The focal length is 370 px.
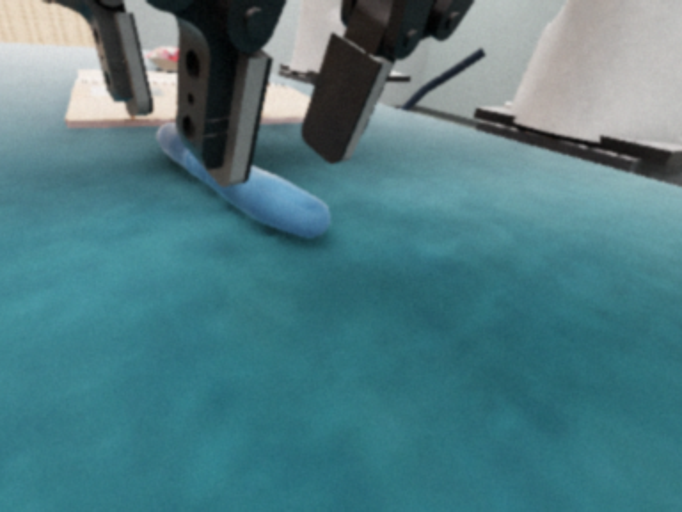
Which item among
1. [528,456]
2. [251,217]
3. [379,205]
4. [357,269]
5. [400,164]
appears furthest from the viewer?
[400,164]

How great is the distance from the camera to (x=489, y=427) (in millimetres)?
68

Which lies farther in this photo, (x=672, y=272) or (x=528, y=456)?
(x=672, y=272)

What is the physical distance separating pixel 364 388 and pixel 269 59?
7.4cm

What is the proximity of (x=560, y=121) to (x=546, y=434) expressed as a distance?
0.330 m

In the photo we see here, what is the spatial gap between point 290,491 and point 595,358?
74 mm

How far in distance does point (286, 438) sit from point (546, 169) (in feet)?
0.760

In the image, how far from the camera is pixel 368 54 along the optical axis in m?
0.113

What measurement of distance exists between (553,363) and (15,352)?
4.36 inches

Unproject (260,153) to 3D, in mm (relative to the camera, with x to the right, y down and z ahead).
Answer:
(-46, -57, 201)

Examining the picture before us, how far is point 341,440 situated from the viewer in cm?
6.1

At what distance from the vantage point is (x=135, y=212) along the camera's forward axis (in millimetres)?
123

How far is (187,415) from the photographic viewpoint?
0.061 metres

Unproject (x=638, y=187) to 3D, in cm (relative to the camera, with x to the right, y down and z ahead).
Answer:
(16.2, -3.8, 21.9)

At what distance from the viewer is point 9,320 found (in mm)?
72

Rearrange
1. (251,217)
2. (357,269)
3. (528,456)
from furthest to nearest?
(251,217)
(357,269)
(528,456)

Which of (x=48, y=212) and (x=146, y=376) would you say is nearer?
(x=146, y=376)

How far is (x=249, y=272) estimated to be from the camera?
0.100 m

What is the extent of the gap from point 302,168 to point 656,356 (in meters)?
0.148

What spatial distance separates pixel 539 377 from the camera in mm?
81

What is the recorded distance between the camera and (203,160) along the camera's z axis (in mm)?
94

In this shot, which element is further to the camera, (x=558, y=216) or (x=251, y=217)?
(x=558, y=216)

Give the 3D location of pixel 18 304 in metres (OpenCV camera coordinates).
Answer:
(-0.073, 0.011, 0.077)
